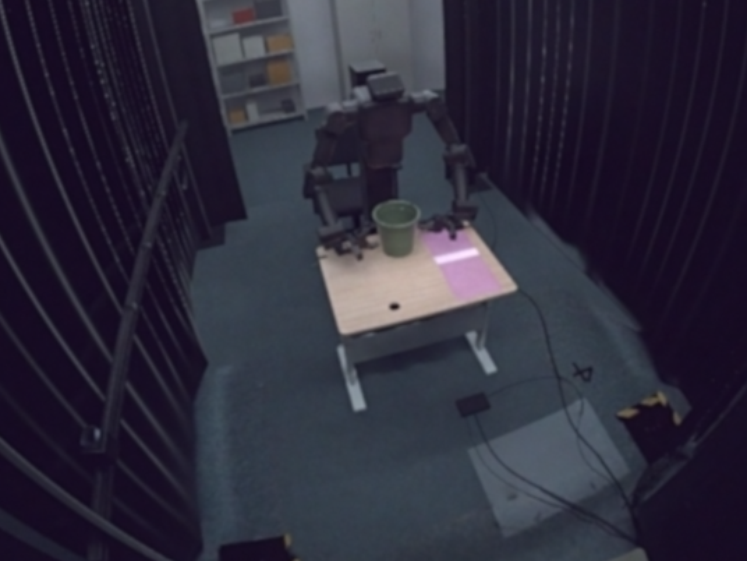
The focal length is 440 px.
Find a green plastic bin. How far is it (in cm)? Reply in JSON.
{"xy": [397, 228], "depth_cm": 192.7}
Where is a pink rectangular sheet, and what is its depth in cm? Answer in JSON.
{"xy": [464, 256], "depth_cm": 200.4}
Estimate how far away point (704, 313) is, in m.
1.569
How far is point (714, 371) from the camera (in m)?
1.549
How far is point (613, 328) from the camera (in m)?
2.262
